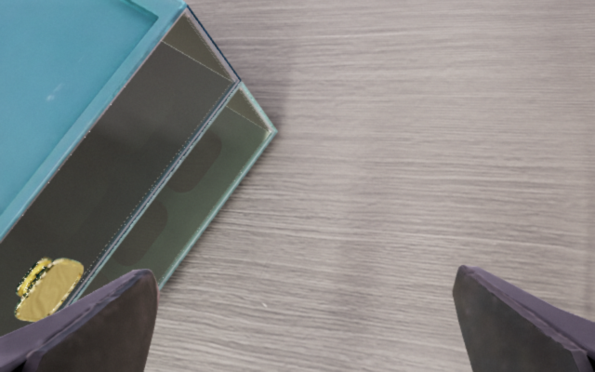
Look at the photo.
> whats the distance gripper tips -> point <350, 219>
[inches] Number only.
9.5
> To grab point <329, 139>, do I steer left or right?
right
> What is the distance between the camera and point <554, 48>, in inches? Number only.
15.0
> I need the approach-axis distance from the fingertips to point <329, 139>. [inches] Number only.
8.7
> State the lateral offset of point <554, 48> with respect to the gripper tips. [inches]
7.4 right
